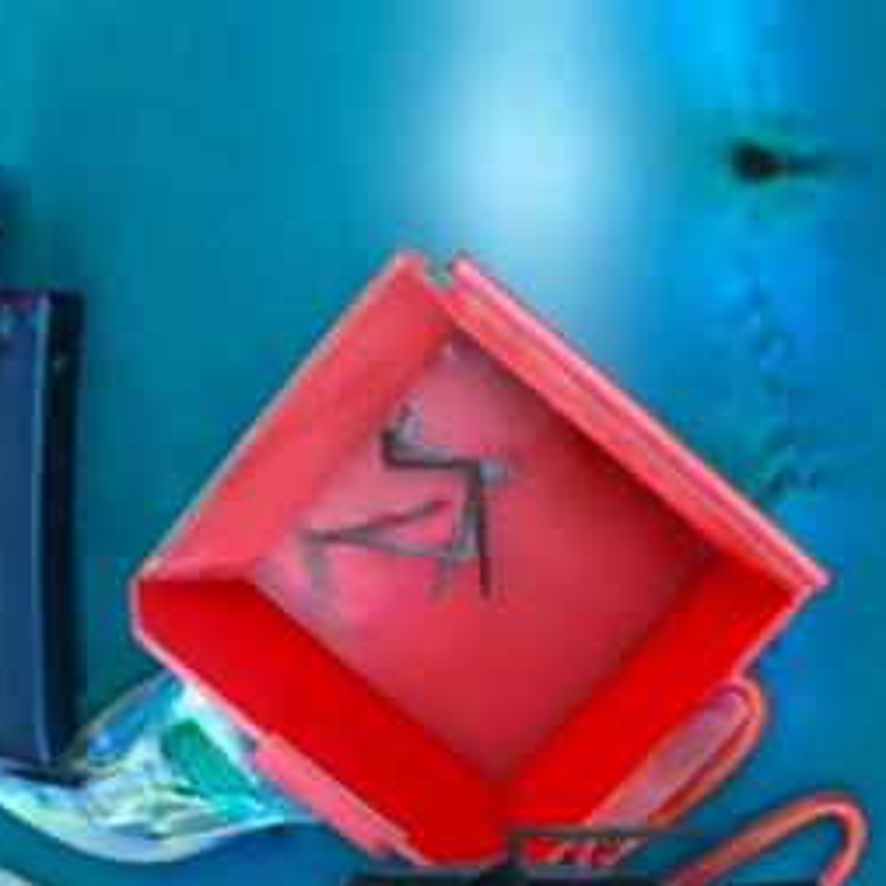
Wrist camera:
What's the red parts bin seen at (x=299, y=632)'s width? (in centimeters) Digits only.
13.8

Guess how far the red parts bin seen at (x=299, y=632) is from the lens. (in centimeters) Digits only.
26.4

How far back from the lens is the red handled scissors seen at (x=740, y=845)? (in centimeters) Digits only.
27.0

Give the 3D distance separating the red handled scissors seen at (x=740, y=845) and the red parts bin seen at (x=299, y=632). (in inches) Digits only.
6.1

